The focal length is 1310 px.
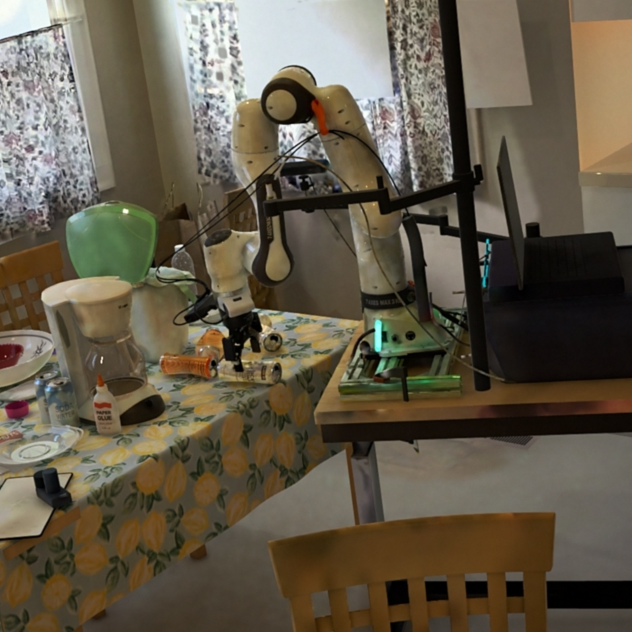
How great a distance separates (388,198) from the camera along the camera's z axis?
2.462m

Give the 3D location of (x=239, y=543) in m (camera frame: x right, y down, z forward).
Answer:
(-0.237, 0.706, 4.070)

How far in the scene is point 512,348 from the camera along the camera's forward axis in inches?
113.14

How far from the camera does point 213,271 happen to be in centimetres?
307.2

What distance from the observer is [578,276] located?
2802 millimetres

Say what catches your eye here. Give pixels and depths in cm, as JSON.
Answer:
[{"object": "clear plate", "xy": [55, 439], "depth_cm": 303.9}, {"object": "flat rectangular board", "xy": [16, 509], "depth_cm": 271.3}, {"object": "chair", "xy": [348, 566], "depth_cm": 196.0}, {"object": "laptop", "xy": [546, 270], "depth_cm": 286.9}]

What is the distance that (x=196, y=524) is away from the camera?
9.866 ft

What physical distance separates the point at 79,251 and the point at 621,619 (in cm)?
170.2

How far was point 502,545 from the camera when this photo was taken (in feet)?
6.391

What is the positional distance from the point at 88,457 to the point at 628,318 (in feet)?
4.012

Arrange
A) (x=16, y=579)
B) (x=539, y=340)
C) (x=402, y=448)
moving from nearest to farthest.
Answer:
(x=16, y=579), (x=539, y=340), (x=402, y=448)

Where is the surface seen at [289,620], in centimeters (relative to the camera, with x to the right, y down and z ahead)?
(-7.4, 83.7, 360.8)

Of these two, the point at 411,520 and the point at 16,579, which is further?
the point at 16,579

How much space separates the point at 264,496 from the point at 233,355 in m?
0.362

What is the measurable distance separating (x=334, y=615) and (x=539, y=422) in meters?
0.992

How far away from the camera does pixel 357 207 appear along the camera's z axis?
294.7cm

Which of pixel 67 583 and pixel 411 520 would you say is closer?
pixel 411 520

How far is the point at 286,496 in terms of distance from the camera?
4.345 metres
